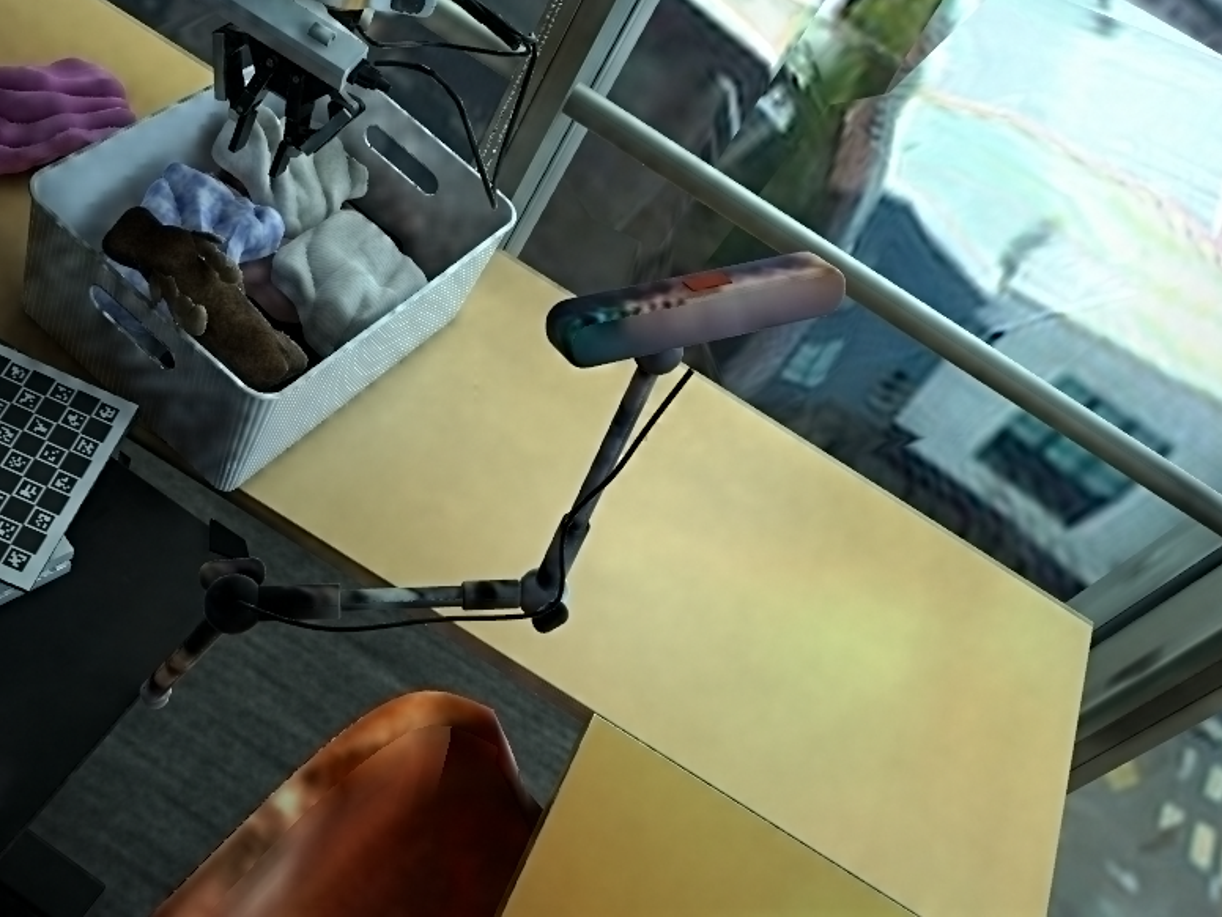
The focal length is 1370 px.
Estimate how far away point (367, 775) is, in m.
1.112
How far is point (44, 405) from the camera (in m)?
1.145
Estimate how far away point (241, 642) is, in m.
1.986
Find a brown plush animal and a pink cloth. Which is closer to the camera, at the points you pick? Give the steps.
Brown plush animal: pixel (246, 352), depth ≈ 114.5 cm
Pink cloth: pixel (76, 111), depth ≈ 139.6 cm
Comparison: 114.5 < 139.6
Closer to the camera: brown plush animal
